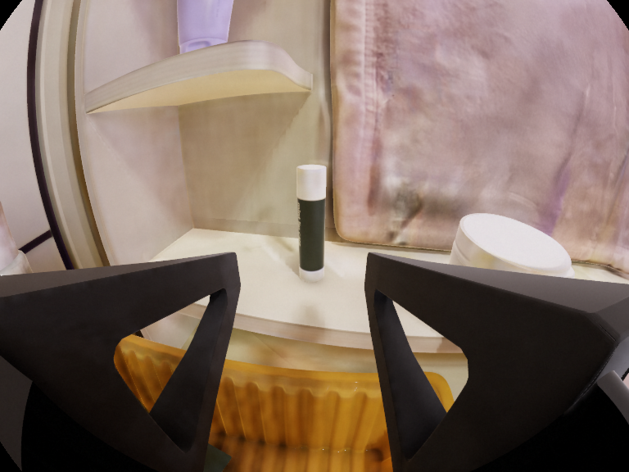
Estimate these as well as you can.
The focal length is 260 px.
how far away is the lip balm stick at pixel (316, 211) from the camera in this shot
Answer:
0.137m
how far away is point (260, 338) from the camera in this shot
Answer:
0.234m
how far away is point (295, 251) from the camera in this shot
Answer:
0.193m
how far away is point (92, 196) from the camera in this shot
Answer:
0.118m
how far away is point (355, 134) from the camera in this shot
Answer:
0.161m
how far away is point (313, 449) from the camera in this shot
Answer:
0.133m
